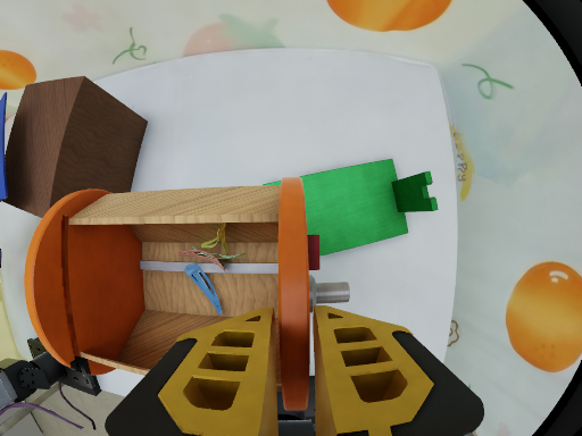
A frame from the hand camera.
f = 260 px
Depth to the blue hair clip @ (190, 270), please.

approximately 18.6 centimetres

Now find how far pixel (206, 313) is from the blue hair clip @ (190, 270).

approximately 3.8 centimetres

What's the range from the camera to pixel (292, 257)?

approximately 8.3 centimetres

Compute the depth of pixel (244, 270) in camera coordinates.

approximately 18.8 centimetres

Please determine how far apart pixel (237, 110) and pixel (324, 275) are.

approximately 26.4 centimetres

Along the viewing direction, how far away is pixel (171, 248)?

approximately 19.4 centimetres

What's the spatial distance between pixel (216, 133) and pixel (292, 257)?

approximately 30.8 centimetres

